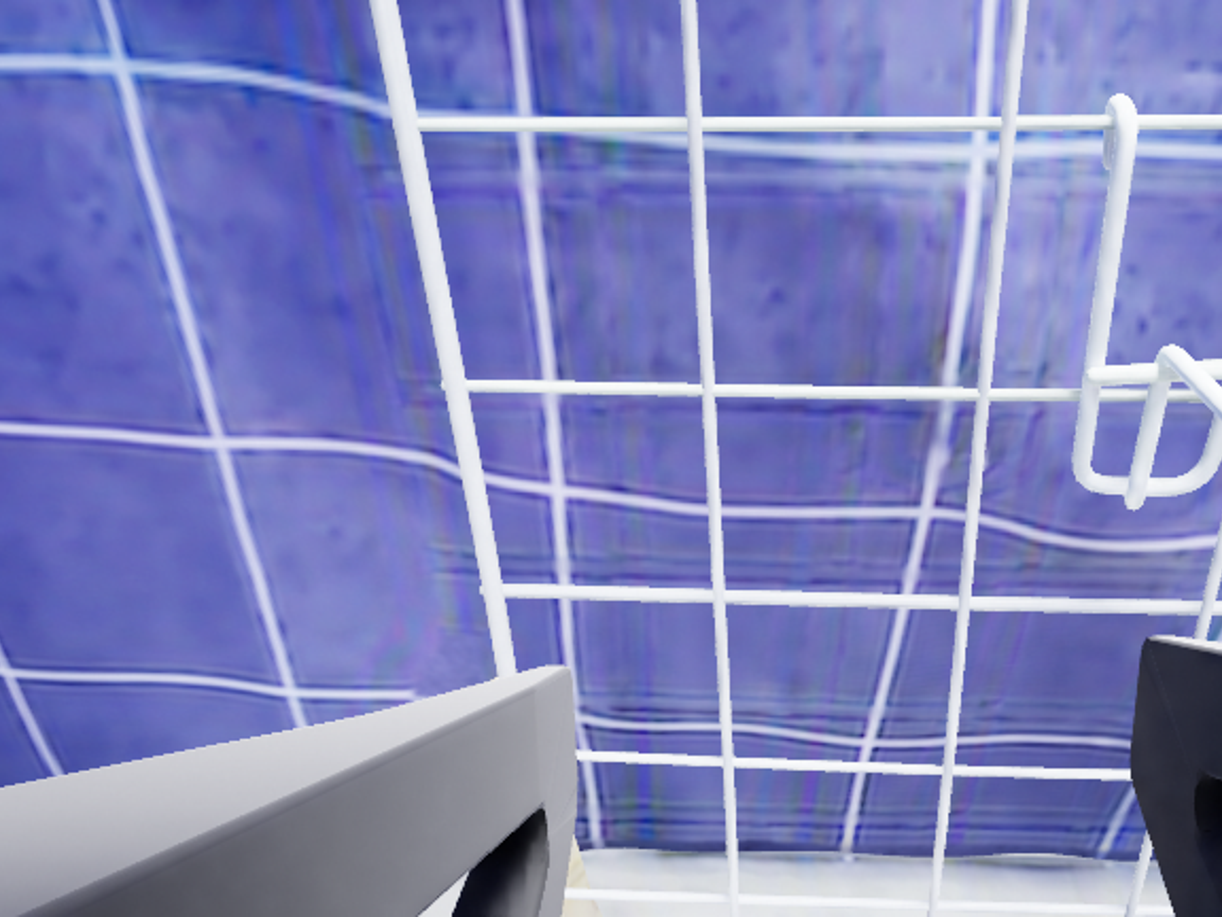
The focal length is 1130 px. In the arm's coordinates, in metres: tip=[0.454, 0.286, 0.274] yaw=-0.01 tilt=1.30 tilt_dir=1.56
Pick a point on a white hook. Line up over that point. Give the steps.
White hook: at (1203, 383)
Where the gripper would land: below the image
Offset right in the image ≈ 0.063 m
Offset up in the image ≈ 0.083 m
Image right, in the arm's axes = (cos(yaw), sin(yaw)) = (cos(-0.01), sin(-0.01)) = (1.000, -0.010)
Image up, in the arm's axes = (-sin(yaw), cos(yaw)) = (0.010, 1.000)
Move = offset right × image right + offset up × image up = 0.063 × (1.000, -0.010) + 0.083 × (0.010, 1.000) = (0.064, 0.082) m
Goal = tip + move = (0.454, 0.286) + (0.064, 0.082) = (0.518, 0.368) m
Distance to move = √(0.064² + 0.082²) = 0.104 m
Lined up before the move (within 0.02 m)? 0.104 ≥ 0.02, so no
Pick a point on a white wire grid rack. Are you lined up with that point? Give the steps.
White wire grid rack: at (459, 400)
Where the gripper would land: below the image
Offset right in the image ≈ -0.064 m
Offset up in the image ≈ 0.112 m
Image right, in the arm's axes = (cos(yaw), sin(yaw)) = (cos(-0.01), sin(-0.01)) = (1.000, -0.010)
Image up, in the arm's axes = (-sin(yaw), cos(yaw)) = (0.010, 1.000)
Move = offset right × image right + offset up × image up = -0.064 × (1.000, -0.010) + 0.112 × (0.010, 1.000) = (-0.063, 0.113) m
Goal = tip + move = (0.454, 0.286) + (-0.063, 0.113) = (0.391, 0.399) m
Distance to move = √((-0.063)² + 0.113²) = 0.129 m
Lined up (within 0.02 m)? 0.129 ≥ 0.02, so no
